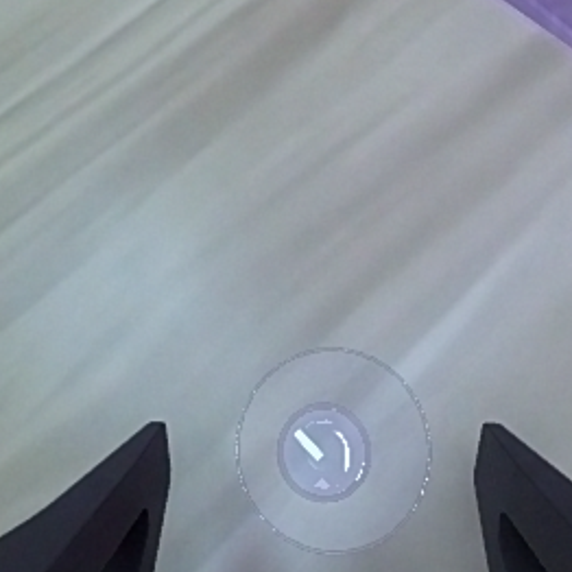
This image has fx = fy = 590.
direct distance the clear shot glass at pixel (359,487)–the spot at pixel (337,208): 7.7 centimetres
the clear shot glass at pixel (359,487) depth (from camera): 14.0 centimetres
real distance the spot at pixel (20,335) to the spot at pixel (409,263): 11.0 centimetres
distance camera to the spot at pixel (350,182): 17.6 centimetres
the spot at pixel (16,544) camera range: 7.3 centimetres
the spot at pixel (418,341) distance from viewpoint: 16.2 centimetres
